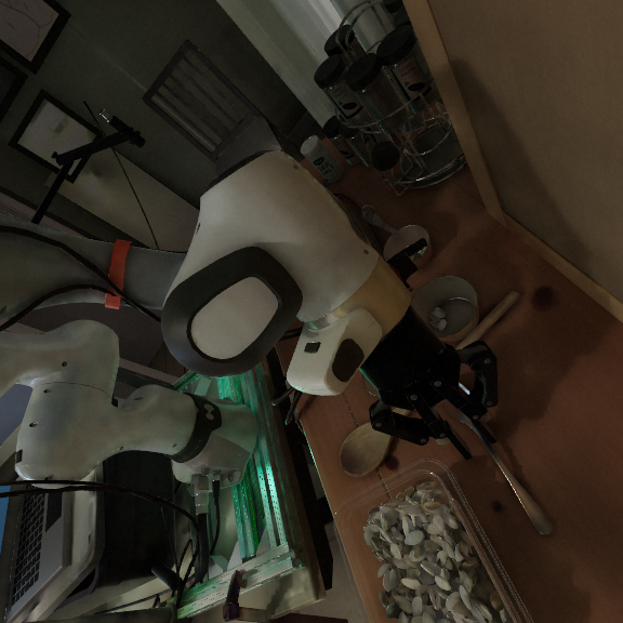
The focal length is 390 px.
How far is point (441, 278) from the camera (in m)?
0.502
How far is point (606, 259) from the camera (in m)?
0.339
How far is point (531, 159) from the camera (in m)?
0.337
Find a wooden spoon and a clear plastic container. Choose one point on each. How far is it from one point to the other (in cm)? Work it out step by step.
Wooden spoon: at (366, 458), depth ≈ 50.4 cm
Clear plastic container: at (358, 568), depth ≈ 40.1 cm
Difference across the image ≈ 8.0 cm
Depth difference = 50.4 − 40.1 = 10.3 cm
Total distance = √(difference across the image² + depth difference²) = √(8.0² + 10.3²) = 13.0 cm
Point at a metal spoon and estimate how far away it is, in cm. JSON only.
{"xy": [528, 505], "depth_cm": 38.0}
